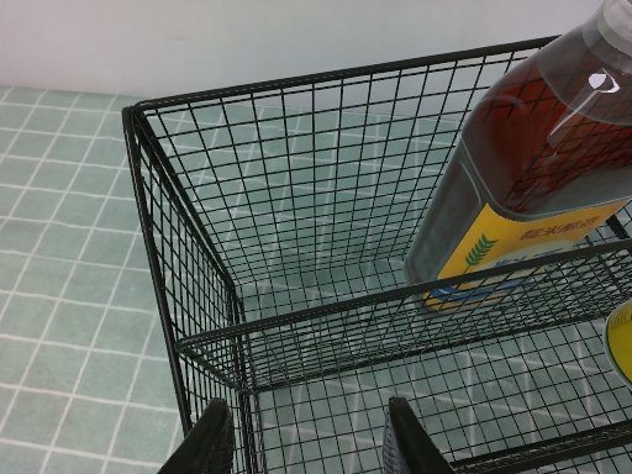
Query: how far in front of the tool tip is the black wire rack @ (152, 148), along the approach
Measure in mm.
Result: 85 millimeters.
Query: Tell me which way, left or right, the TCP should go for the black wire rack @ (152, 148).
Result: Left.
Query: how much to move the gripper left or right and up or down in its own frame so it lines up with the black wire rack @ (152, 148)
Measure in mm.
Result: 71 millimeters to the left, then 72 millimeters up.
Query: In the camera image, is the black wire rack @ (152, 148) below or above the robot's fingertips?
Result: Above.
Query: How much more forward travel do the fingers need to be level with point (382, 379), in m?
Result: 0.169 meters.
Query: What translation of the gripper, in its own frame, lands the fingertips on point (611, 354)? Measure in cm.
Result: 14.9 centimeters to the right, then 2.6 centimeters down, then 6.6 centimeters forward.
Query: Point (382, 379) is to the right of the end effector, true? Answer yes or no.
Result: Yes.
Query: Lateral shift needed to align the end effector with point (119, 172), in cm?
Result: 21.9 centimeters to the left.
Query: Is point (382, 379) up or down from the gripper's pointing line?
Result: Down.
